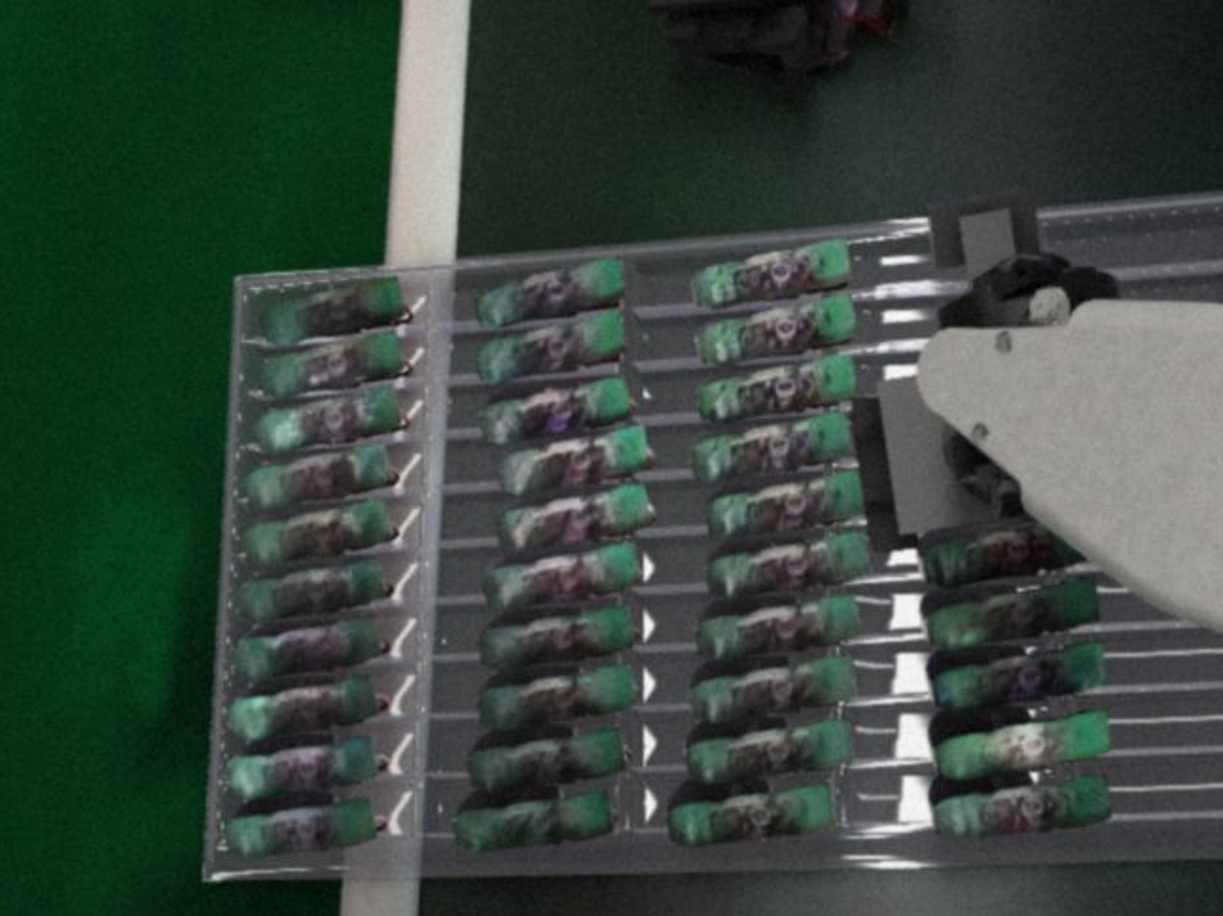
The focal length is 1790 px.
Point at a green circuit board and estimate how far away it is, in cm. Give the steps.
Location: (601, 629)
Edges: (477, 644), (632, 623)
Apparent size = sqrt((632 - 477)^2 + (644 - 623)^2) = 156 px
Physical size: about 7.6 cm
Depth = focal length * physical size / apparent size = 1790 * 7.6 / 156 = 87.2 cm
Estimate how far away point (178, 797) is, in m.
0.922
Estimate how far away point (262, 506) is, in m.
0.897
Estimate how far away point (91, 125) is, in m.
1.027
